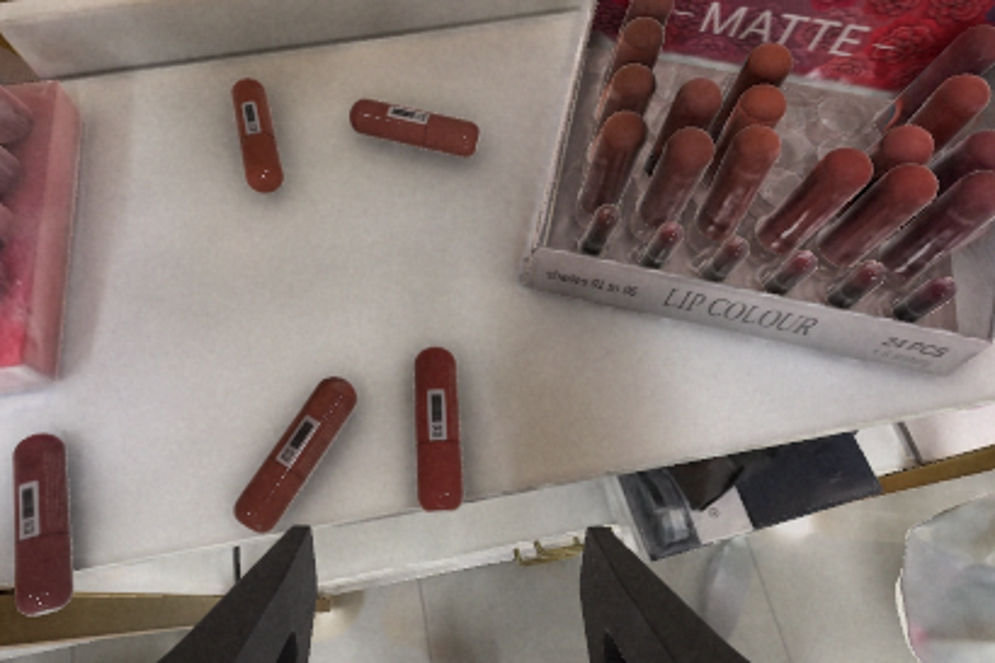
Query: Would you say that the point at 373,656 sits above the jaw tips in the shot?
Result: No.
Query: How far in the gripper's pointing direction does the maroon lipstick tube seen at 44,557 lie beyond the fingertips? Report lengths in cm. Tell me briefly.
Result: 12.5 cm along the approach axis.
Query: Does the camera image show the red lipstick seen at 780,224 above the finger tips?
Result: Yes.
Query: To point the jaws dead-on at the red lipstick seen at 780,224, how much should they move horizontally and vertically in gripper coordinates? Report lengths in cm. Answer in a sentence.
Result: Shift 17.0 cm to the right and 1.8 cm down.
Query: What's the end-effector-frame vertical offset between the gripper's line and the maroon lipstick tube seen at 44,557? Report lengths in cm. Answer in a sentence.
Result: Nudge it 13.3 cm down.
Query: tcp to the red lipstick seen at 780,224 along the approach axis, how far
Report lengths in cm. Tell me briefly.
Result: Estimated 23.1 cm.
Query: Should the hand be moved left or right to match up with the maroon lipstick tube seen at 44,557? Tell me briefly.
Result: The maroon lipstick tube seen at 44,557? left.
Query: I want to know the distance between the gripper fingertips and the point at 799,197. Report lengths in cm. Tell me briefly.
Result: Around 27.9 cm to the point at 799,197.
